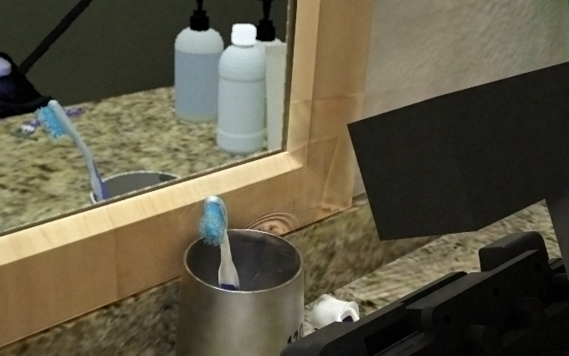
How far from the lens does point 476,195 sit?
0.13 metres

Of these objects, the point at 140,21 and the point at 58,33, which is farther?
the point at 140,21

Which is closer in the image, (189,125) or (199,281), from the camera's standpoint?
(199,281)

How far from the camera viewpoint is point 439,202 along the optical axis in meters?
0.13

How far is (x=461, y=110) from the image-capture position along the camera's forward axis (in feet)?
0.42

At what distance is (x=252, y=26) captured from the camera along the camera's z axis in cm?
48.2

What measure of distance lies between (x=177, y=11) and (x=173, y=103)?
0.196ft

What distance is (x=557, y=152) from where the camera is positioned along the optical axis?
0.15 m

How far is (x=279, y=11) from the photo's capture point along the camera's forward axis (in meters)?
0.49

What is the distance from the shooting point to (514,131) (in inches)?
5.43

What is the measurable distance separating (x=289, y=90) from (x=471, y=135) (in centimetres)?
40.4

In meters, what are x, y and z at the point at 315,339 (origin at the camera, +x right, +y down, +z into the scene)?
(0.007, 0.039, 0.175)

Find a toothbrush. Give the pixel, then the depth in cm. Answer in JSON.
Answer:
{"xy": [228, 272], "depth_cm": 42.7}

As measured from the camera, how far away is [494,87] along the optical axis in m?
0.14

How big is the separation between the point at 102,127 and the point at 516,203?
334 millimetres

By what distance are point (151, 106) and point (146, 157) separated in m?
0.03

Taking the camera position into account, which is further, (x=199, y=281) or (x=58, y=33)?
(x=199, y=281)

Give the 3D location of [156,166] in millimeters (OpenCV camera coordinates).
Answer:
(-84, -8, 469)
